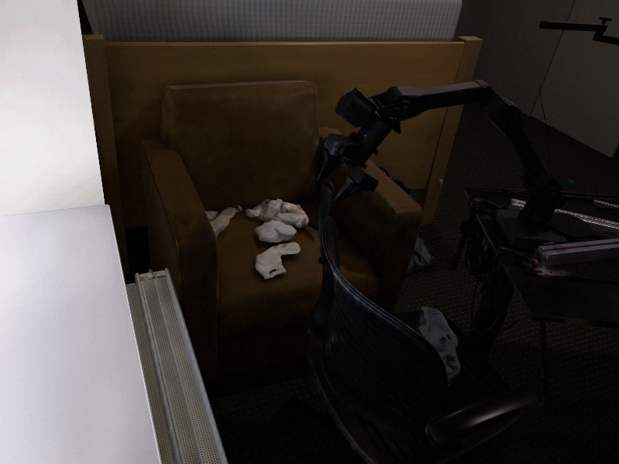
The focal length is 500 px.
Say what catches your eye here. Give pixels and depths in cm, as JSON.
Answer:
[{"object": "black office chair", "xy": [335, 316], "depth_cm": 115.5}, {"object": "flat white sock", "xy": [268, 270], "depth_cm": 158.9}]

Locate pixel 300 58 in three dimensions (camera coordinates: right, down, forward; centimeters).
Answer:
(-3.8, -68.3, 198.2)

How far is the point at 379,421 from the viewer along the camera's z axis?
1064 mm

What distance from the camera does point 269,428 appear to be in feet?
5.39

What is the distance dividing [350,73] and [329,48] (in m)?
0.16

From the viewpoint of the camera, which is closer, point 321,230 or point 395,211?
point 321,230

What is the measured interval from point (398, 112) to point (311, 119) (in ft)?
2.94

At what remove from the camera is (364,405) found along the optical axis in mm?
1086

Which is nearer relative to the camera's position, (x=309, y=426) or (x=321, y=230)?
(x=321, y=230)

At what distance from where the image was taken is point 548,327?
2232 mm

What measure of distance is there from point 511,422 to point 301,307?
686 millimetres

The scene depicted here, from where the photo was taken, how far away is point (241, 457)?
60.86 inches

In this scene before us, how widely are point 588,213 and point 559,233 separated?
11.61 inches

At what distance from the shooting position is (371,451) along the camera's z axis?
1.11 m

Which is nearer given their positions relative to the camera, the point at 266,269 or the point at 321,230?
the point at 321,230

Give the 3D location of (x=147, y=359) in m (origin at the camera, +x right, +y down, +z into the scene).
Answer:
(-0.352, 0.277, 1.072)

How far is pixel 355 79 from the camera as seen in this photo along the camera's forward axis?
7.029ft

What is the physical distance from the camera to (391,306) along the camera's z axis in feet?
5.92
